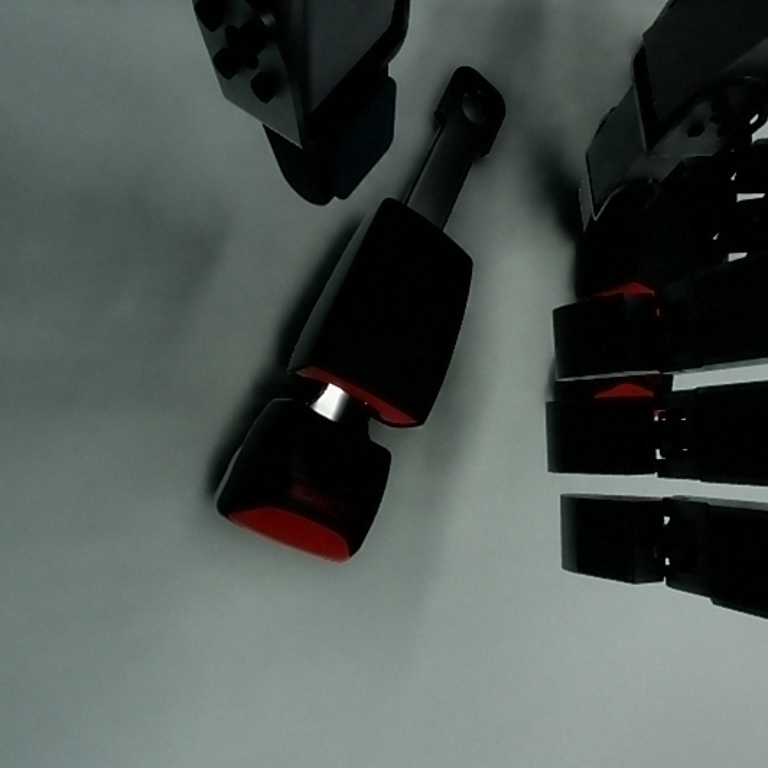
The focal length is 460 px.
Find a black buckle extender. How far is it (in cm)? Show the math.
Pixel: (292, 497)
Opposite edges: (247, 436), (380, 503)
Span in the image = sqrt((380 - 247)**2 + (503 - 436)**2) = 149 px
Actual span ~ 5.2 cm
Distance from the camera = focal length * actual span / span in the image = 460 * 5.2 / 149 = 16.1 cm
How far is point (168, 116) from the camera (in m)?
0.16
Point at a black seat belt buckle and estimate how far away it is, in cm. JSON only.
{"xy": [364, 305], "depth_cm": 15.5}
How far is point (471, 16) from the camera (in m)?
0.21
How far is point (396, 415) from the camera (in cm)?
17.0
